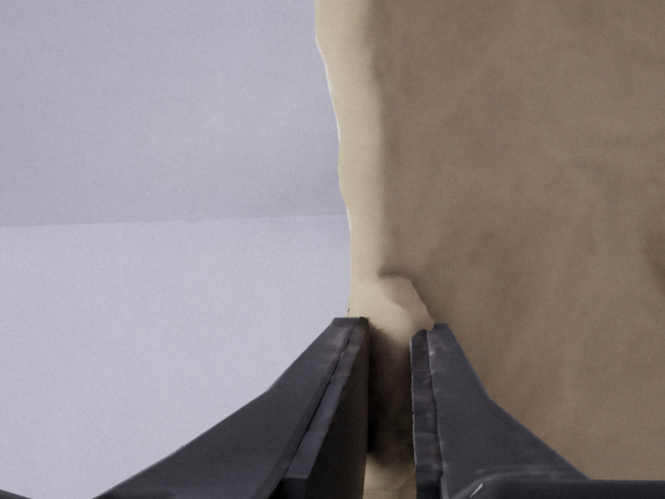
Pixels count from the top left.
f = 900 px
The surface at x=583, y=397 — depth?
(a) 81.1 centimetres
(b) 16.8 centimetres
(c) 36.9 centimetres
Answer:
(b)
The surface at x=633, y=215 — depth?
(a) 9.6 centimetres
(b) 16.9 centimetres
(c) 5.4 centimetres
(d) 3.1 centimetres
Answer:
(b)
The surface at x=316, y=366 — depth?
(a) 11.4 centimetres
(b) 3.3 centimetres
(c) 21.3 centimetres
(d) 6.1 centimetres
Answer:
(a)
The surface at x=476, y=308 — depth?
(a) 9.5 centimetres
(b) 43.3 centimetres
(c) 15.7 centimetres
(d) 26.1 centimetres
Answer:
(c)
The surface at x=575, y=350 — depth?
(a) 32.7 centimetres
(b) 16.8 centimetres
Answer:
(b)
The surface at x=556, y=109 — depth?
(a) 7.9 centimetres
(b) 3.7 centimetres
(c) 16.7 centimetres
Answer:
(c)
